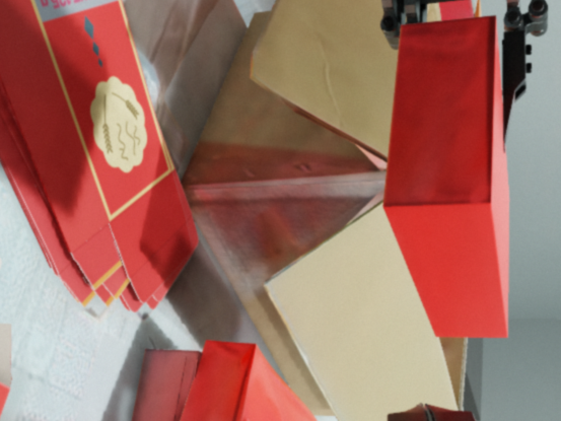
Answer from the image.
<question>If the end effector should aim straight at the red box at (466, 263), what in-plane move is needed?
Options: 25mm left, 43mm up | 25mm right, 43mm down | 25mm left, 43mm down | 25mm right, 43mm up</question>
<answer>25mm right, 43mm up</answer>
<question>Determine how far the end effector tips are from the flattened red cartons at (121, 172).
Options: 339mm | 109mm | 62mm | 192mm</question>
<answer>339mm</answer>
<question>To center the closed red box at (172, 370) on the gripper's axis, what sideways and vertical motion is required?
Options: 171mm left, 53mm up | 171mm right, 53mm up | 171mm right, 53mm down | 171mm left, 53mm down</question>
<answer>171mm left, 53mm down</answer>
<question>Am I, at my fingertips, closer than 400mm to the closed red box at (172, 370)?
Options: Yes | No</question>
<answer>Yes</answer>
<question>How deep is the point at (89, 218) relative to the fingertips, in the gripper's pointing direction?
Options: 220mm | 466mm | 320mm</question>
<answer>220mm</answer>
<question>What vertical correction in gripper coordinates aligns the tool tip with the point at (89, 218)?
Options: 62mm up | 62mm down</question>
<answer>62mm up</answer>
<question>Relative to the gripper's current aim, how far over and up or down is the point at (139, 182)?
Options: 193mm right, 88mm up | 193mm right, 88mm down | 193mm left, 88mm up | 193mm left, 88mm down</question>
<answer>193mm left, 88mm up</answer>
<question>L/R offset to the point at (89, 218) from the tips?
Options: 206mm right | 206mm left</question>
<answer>206mm left</answer>
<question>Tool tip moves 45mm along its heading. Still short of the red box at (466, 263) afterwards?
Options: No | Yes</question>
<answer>Yes</answer>
